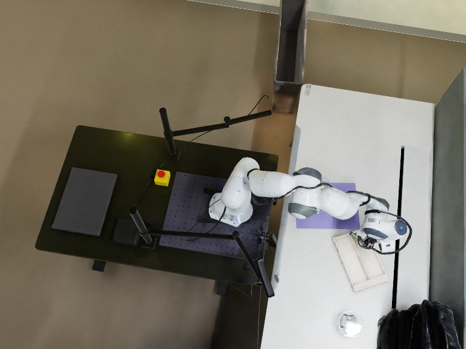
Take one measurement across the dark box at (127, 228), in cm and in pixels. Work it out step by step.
Actual span ≈ 12.6 cm
Edges: (125, 244), (129, 219)
Span in pixels = √((129 − 125)² + (244 − 219)²) = 25 px
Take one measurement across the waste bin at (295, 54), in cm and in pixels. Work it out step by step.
Actual span ≈ 20.4 cm
Edges: (275, 55), (305, 57)
Span in pixels = √((305 − 275)² + (57 − 55)²) = 30 px
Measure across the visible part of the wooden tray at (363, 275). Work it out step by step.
Actual span ≈ 28.2 cm
Edges: (350, 233), (371, 287)
Span in pixels = √((371 − 350)² + (287 − 233)²) = 58 px
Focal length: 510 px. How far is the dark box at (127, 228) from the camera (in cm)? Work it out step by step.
Depth = focal length × actual span ÷ span in pixels = 510 × 12.6 ÷ 25 = 257.0 cm
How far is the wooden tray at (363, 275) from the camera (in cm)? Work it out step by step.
Depth = focal length × actual span ÷ span in pixels = 510 × 28.2 ÷ 58 = 248.0 cm
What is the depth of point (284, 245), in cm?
258.5
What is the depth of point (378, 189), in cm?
271.2
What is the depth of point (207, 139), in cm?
364.8
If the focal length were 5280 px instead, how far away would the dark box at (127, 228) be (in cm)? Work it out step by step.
Depth = focal length × actual span ÷ span in pixels = 5280 × 12.6 ÷ 25 = 2661.1 cm
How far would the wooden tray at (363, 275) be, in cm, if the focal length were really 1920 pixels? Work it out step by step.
Depth = focal length × actual span ÷ span in pixels = 1920 × 28.2 ÷ 58 = 933.5 cm
